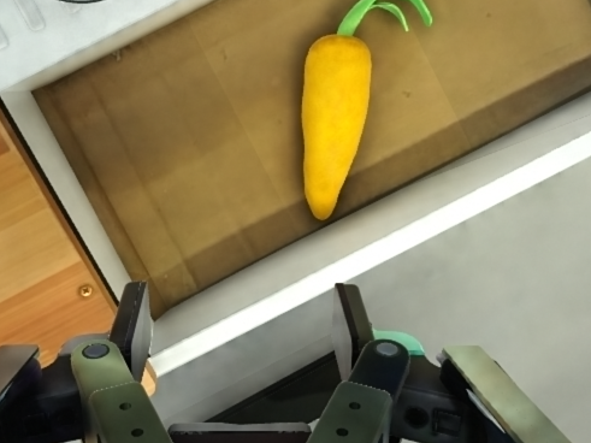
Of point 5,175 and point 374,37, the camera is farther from point 374,37.
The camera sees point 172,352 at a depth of 0.337 m.
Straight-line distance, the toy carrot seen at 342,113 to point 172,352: 0.157 m.
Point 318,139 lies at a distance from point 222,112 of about 0.065 m.
